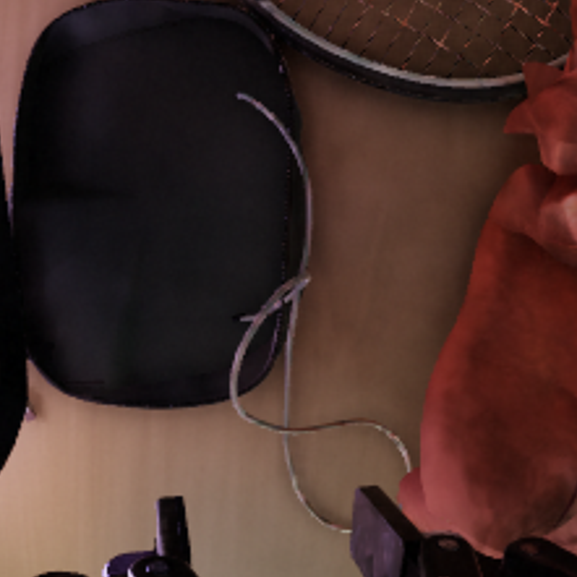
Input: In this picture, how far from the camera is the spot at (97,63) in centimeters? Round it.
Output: 35 cm
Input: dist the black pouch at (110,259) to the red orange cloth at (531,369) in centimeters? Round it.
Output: 24 cm
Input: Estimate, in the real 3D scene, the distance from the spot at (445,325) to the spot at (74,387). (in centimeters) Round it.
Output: 22 cm
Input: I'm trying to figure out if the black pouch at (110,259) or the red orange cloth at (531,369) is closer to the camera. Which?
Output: the red orange cloth
